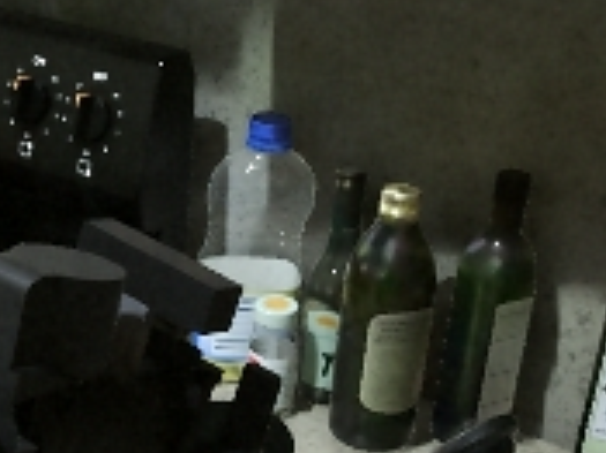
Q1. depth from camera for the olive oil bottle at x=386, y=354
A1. Approx. 113.1 cm.

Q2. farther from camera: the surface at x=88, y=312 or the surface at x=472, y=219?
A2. The surface at x=472, y=219.

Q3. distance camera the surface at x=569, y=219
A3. Approx. 114.7 cm.

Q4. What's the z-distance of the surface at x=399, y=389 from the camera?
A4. Approx. 115.0 cm.

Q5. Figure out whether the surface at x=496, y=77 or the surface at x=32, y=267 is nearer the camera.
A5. The surface at x=32, y=267.

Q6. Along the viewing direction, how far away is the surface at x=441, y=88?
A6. Approx. 116.8 cm.

